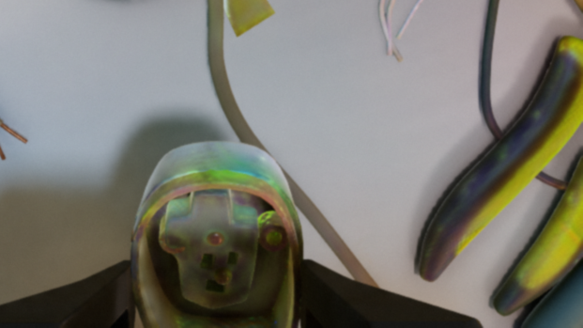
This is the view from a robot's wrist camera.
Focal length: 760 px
### What's the straight-line gap from fingertip to the yellow handled cutters at 471,204?
~0.110 m

